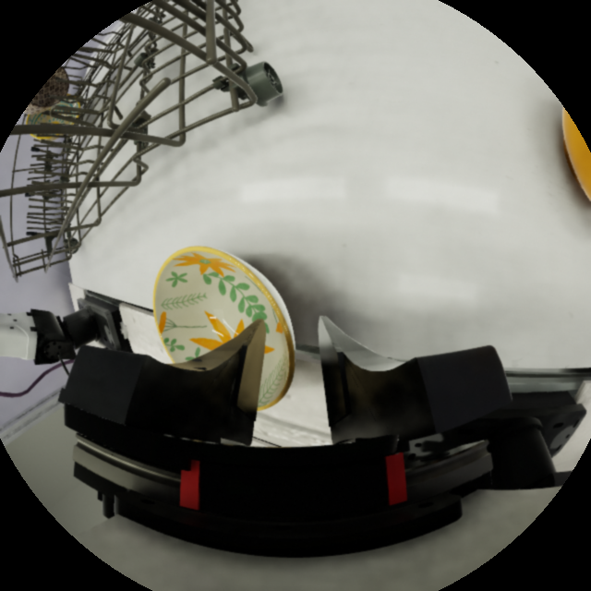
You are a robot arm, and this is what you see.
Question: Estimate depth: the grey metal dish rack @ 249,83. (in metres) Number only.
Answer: 0.092

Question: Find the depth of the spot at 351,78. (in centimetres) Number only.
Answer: 10.1

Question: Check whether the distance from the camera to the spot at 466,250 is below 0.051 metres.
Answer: No.

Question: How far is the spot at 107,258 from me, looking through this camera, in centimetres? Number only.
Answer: 26.8

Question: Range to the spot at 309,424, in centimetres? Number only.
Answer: 20.3

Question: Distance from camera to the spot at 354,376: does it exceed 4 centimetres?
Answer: Yes.

